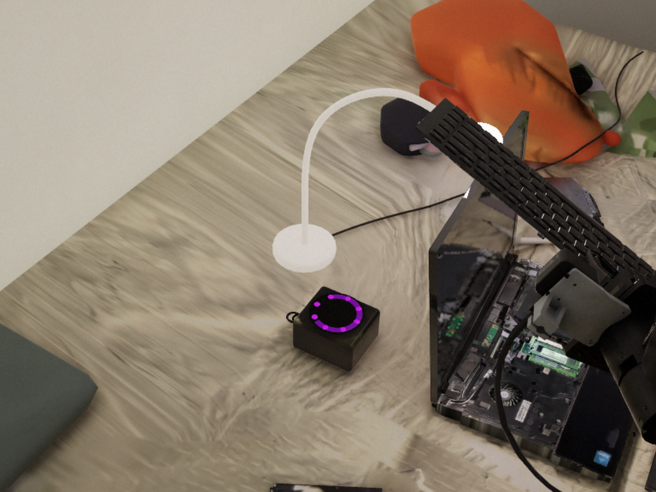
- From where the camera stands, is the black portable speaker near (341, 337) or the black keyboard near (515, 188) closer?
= black keyboard
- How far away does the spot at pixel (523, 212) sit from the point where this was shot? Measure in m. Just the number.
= 0.889
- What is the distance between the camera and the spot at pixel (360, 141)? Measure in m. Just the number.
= 1.682
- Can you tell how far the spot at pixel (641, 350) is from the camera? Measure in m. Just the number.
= 0.784
